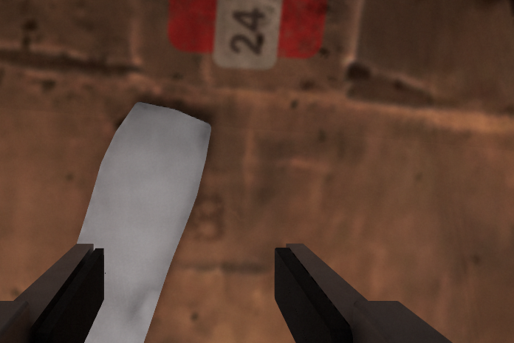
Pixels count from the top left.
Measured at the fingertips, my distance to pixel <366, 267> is 0.076 m.
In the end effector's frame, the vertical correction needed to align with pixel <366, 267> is 0.013 m down.
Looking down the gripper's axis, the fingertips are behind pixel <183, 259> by 0.042 m.
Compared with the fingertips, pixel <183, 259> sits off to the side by 0.002 m left.
